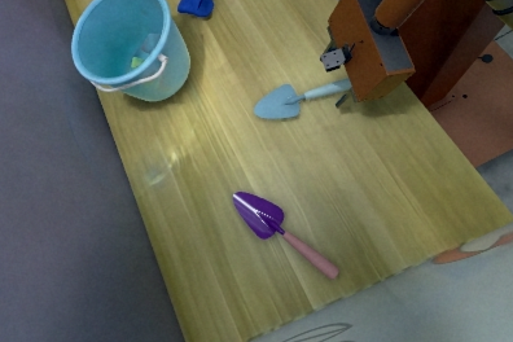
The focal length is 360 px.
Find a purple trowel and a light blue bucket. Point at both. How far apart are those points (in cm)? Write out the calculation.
Purple trowel: at (264, 213), depth ≈ 67.0 cm
Light blue bucket: at (106, 61), depth ≈ 79.5 cm
Offset across the image ≈ 45.3 cm
Depth offset = 79.5 - 67.0 = 12.5 cm
Total distance = √(offset across the image² + depth offset²) = √(45.3² + 12.5²) = 47.0 cm
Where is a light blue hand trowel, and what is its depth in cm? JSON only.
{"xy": [285, 93], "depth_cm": 72.0}
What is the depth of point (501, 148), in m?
1.000
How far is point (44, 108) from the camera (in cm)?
62.8
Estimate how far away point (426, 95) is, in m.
0.931
